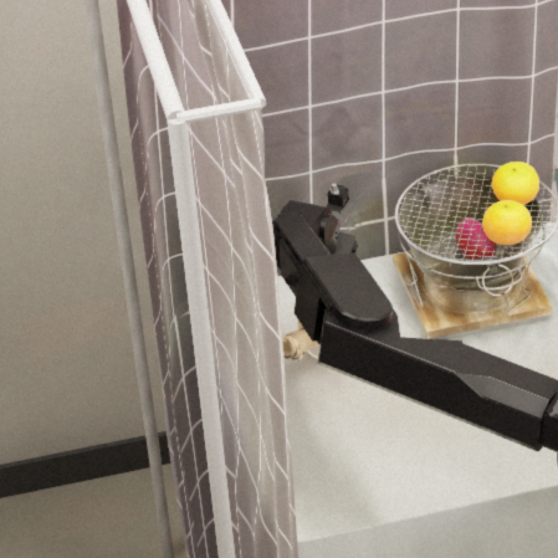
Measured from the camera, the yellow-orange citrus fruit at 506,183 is 3.27 m away.
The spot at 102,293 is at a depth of 3.92 m.
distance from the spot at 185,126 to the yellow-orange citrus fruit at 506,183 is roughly 1.07 m
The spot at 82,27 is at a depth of 3.57 m.
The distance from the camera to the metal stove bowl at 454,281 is 3.28 m.
